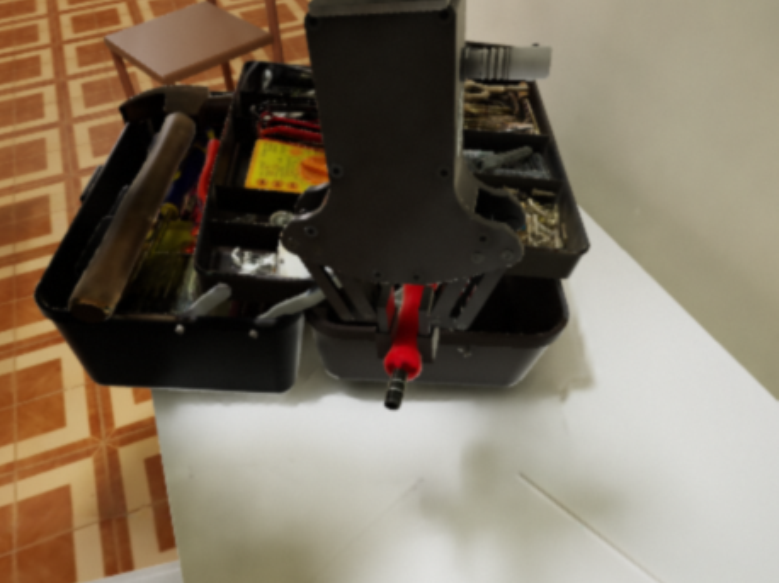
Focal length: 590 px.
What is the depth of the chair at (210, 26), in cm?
179.0
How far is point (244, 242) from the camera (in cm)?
43.5
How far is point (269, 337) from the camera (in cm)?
41.8
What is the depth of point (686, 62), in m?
0.482
